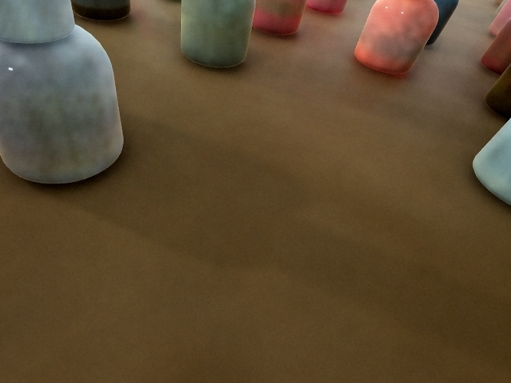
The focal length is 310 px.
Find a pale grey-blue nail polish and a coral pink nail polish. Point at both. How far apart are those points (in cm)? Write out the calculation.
Pale grey-blue nail polish: pixel (53, 86), depth ≈ 6.1 cm
Coral pink nail polish: pixel (401, 24), depth ≈ 14.0 cm
Gap across the image ≈ 12.3 cm
Depth gap = 14.0 − 6.1 = 7.9 cm
Straight-line distance = √(gap across the image² + depth gap²) = √(12.3² + 7.9²) = 14.6 cm
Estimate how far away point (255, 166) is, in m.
0.094
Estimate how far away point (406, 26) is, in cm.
14.0
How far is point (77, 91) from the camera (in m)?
0.064
